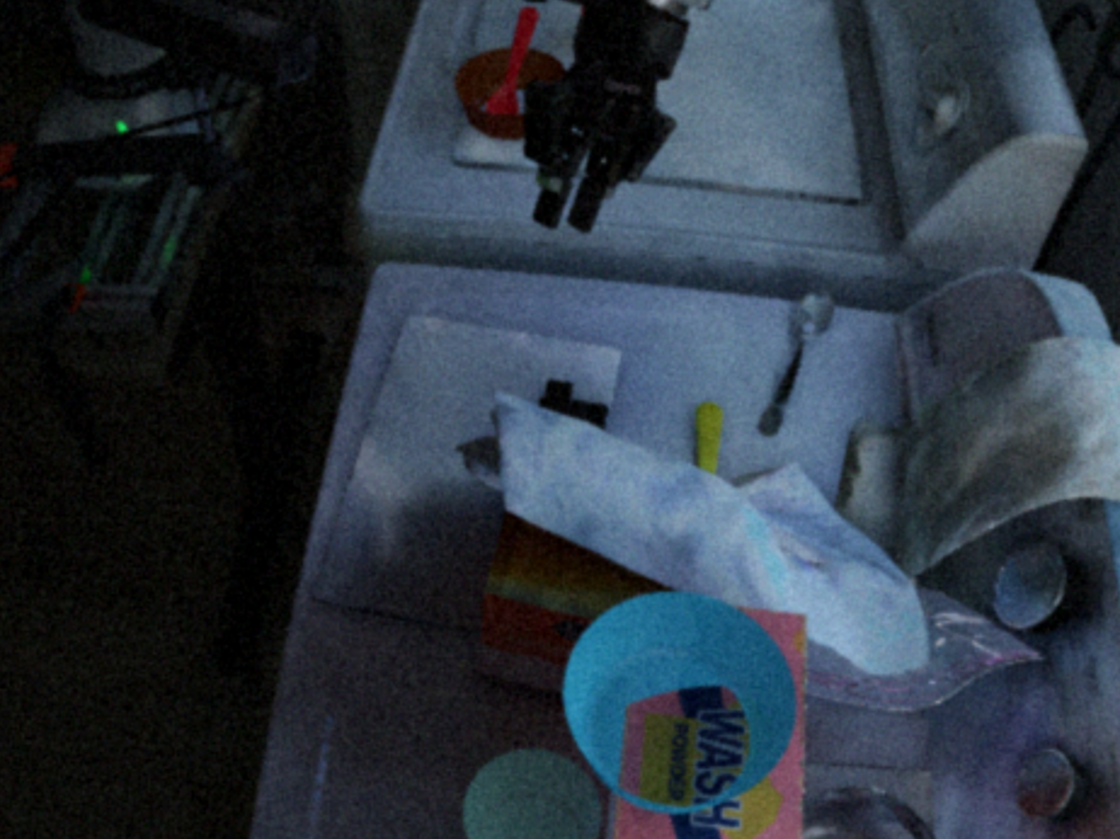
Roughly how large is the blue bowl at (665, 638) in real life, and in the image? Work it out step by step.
True span: about 11.8 cm
Edges: (580, 749), (780, 649)
Span in the image = sqrt((780 - 580)^2 + (749 - 649)^2) = 224 px
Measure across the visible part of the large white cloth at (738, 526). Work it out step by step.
True span: about 34.3 cm
Edges: (492, 421), (920, 605)
Span in the image = sqrt((920 - 492)^2 + (605 - 421)^2) = 466 px
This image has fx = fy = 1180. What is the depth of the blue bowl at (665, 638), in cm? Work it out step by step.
Distance from the camera = focal length * true span / span in the image = 1180 * 11.8 / 224 = 62.2 cm
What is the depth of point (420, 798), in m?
0.820
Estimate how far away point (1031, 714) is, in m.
0.808
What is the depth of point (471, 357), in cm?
101.6
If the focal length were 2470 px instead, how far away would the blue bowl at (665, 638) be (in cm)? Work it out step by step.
Distance from the camera = focal length * true span / span in the image = 2470 * 11.8 / 224 = 130.1 cm
